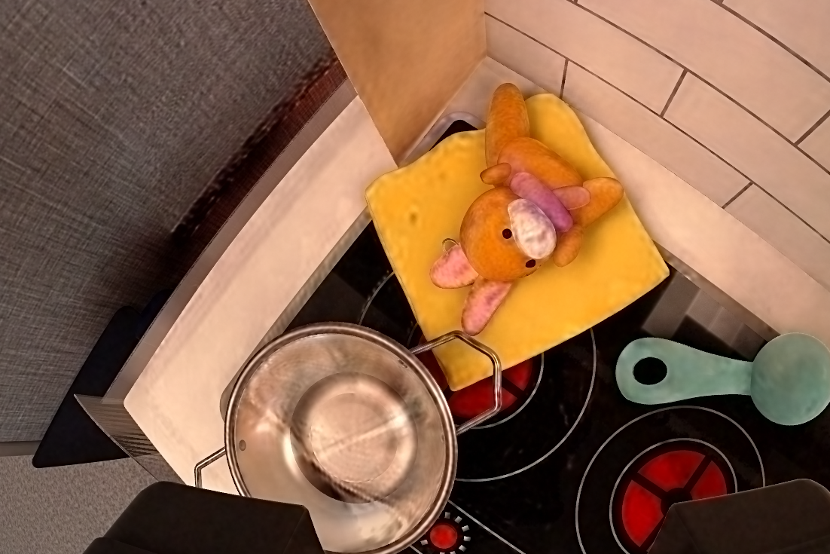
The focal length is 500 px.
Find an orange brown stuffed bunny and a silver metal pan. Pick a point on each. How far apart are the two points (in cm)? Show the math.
Orange brown stuffed bunny: pixel (511, 221), depth ≈ 19.1 cm
Silver metal pan: pixel (370, 475), depth ≈ 19.9 cm
Offset in the image plane ≈ 12.6 cm
Depth offset = 19.9 − 19.1 = 0.8 cm
Distance = √(offset in the image plane² + depth offset²) = √(12.6² + 0.8²) = 12.6 cm
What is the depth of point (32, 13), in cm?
14.0
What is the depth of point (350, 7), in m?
0.143
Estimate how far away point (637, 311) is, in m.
0.211
